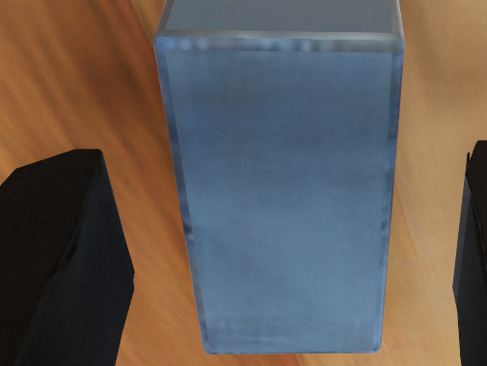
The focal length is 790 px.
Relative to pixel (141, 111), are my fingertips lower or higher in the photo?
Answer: lower
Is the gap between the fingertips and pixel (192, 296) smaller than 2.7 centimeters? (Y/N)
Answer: N
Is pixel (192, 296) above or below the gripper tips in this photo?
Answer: below
